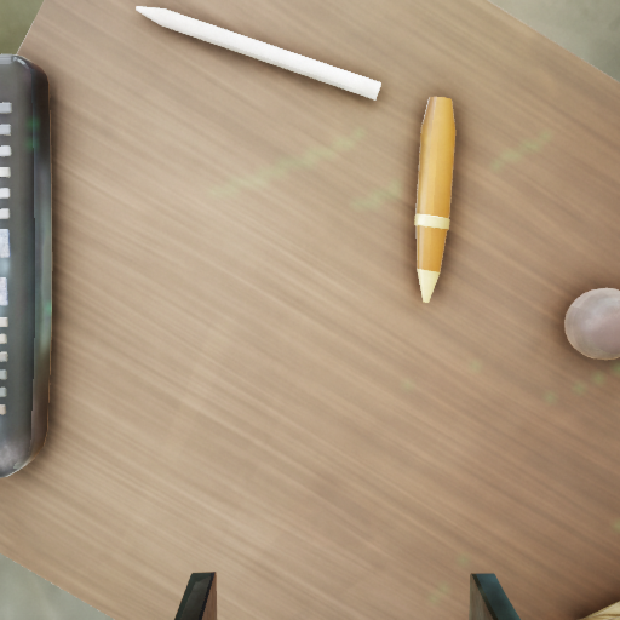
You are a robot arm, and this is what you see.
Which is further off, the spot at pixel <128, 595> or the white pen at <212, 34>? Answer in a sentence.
Depth comparison of the spot at pixel <128, 595> and the white pen at <212, 34>: the farther is the spot at pixel <128, 595>.
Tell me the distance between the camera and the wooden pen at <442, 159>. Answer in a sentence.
The range from the camera to the wooden pen at <442, 159> is 284 mm.
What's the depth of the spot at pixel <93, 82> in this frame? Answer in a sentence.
The distance from the camera to the spot at pixel <93, 82> is 298 mm.
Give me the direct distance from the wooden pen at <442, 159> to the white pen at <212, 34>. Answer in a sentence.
Taking depth into account, the wooden pen at <442, 159> and the white pen at <212, 34> are 129 mm apart.
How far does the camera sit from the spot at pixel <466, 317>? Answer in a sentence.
The camera sees the spot at pixel <466, 317> at a depth of 305 mm.
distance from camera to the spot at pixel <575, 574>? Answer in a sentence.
The spot at pixel <575, 574> is at a depth of 319 mm.
